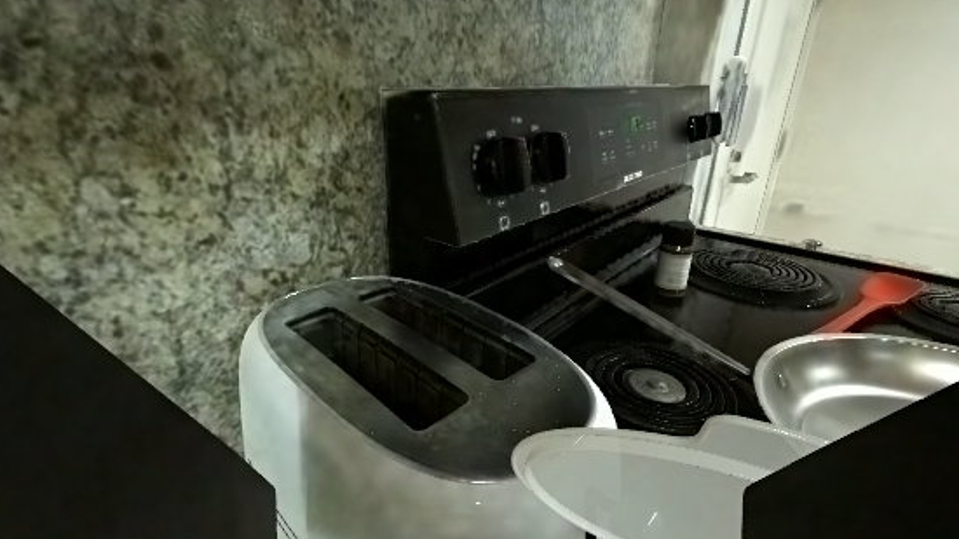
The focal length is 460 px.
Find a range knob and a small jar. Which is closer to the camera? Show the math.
Range knob: at (558, 166), depth ≈ 46.2 cm
Small jar: at (665, 285), depth ≈ 67.1 cm
Compare the depths: 46.2 < 67.1
Closer to the camera: range knob
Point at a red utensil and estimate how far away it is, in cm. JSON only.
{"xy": [893, 290], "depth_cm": 65.2}
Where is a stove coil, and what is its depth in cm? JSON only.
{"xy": [668, 395], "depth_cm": 44.9}
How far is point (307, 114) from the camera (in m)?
0.371
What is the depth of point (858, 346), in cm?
45.7
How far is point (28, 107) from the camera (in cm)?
25.2
